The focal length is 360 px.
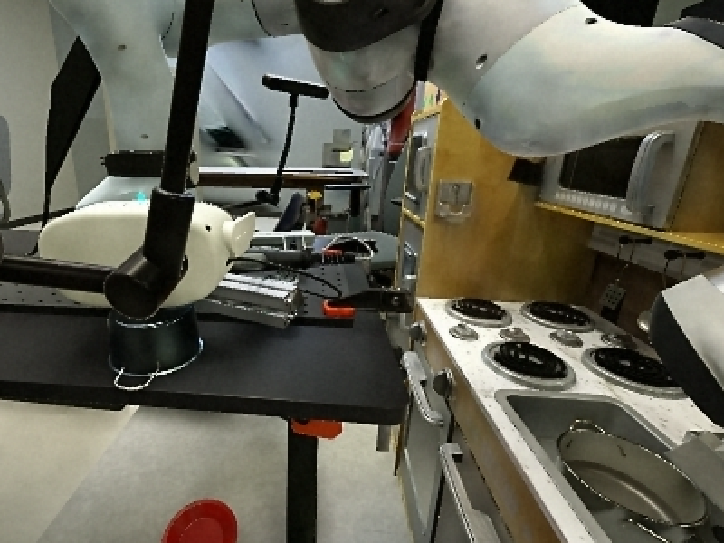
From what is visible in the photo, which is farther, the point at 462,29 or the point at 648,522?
the point at 648,522

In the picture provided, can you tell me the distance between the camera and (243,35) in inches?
15.98

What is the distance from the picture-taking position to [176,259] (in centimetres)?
19.5

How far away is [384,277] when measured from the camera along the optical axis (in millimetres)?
1589

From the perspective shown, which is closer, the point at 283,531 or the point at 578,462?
the point at 578,462

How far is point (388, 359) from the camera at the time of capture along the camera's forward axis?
39.6 centimetres

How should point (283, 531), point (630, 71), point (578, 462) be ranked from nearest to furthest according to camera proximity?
point (630, 71), point (578, 462), point (283, 531)

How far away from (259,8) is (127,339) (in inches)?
14.75

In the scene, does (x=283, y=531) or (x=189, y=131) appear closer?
(x=189, y=131)

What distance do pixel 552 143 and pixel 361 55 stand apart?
0.174 m

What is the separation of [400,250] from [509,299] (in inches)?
13.20

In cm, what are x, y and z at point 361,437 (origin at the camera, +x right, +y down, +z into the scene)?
(-3.0, 54.8, 124.4)

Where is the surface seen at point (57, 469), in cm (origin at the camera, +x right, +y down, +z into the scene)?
(-90.6, 58.7, 90.8)

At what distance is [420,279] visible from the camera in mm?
928

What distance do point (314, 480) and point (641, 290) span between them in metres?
0.733

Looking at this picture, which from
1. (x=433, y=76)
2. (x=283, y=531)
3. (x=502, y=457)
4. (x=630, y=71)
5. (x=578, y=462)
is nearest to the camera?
(x=630, y=71)

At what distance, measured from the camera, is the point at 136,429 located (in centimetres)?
109.4

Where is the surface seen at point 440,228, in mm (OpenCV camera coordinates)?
(162, -103, 891)

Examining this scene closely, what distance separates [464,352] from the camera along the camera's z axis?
2.341 ft

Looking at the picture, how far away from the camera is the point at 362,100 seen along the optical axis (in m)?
0.384

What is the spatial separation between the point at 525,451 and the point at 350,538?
25.68 inches

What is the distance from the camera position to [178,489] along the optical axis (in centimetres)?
93.7

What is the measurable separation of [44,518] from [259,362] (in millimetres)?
990
